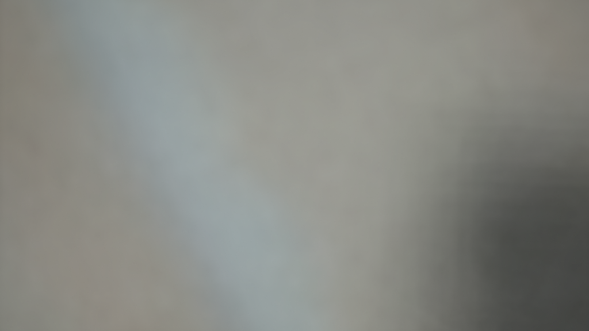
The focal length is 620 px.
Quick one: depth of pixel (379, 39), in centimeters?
8.9 centimeters

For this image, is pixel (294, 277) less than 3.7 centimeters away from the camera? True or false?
false

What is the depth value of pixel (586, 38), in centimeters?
8.8 centimeters

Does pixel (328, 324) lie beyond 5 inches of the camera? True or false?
false

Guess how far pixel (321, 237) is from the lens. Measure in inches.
3.6 inches

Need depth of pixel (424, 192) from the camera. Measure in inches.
3.5 inches

